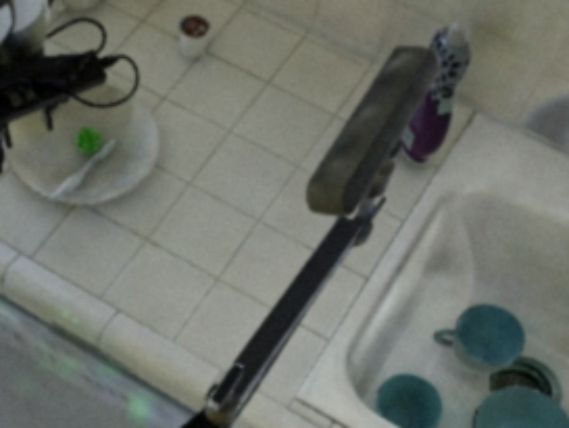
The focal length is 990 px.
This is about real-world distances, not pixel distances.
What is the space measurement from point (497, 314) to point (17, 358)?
0.717m

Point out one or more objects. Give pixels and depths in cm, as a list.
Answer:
- dishwasher door [5, 372]: 154.0 cm
- teal cup [490, 341]: 154.2 cm

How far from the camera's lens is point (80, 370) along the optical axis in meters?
1.327

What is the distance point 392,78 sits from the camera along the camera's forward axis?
792 millimetres

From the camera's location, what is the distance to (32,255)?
129.5 cm

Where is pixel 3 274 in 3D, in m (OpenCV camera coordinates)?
(-0.369, 0.078, 1.274)

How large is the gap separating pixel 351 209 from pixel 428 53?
0.495ft

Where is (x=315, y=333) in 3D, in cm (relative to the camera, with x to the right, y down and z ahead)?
(4.0, 15.4, 129.3)

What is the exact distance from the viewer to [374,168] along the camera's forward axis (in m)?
0.753

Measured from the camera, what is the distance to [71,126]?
4.653 feet

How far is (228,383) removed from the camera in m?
0.719

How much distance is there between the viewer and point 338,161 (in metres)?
0.742

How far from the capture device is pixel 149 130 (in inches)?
55.59
